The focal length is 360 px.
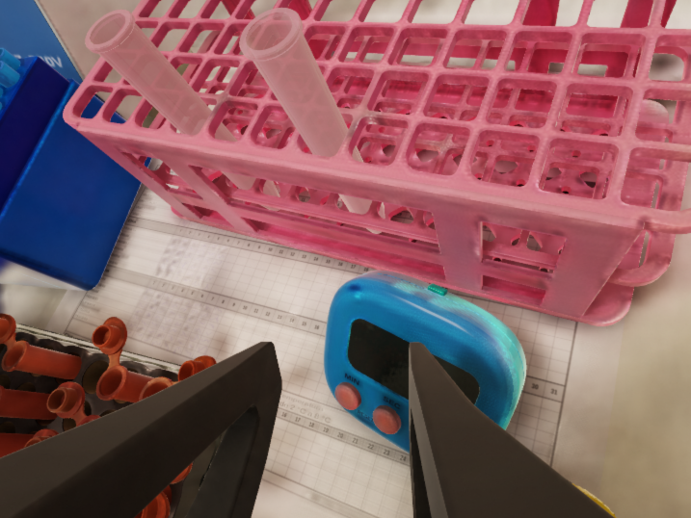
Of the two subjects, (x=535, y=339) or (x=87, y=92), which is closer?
(x=535, y=339)

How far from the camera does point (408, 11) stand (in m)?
0.140

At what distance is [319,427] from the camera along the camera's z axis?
0.152 metres

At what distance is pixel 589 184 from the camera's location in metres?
0.154

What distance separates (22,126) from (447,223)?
219mm

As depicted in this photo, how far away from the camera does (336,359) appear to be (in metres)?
0.133

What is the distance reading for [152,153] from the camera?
0.549 ft

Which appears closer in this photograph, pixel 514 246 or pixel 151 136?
pixel 514 246

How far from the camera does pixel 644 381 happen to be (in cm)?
11.4

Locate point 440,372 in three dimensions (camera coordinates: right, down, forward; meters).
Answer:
(0.017, 0.020, 0.059)

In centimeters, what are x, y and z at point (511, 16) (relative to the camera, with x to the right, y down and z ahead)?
(8.9, -12.6, 19.5)

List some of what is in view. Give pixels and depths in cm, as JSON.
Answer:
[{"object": "orange microtube", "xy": [32, 361], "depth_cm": 16.8}, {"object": "translucent tube", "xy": [277, 36], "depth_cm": 10.7}, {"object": "pink tube rack", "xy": [587, 110], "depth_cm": 16.5}]

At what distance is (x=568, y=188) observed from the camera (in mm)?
153

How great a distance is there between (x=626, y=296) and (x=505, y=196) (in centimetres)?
7.8

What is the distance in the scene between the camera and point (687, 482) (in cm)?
9.7

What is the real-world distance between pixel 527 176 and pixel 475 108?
1.56 inches

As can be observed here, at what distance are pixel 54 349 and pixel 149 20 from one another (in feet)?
0.525

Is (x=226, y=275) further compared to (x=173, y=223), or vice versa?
(x=173, y=223)
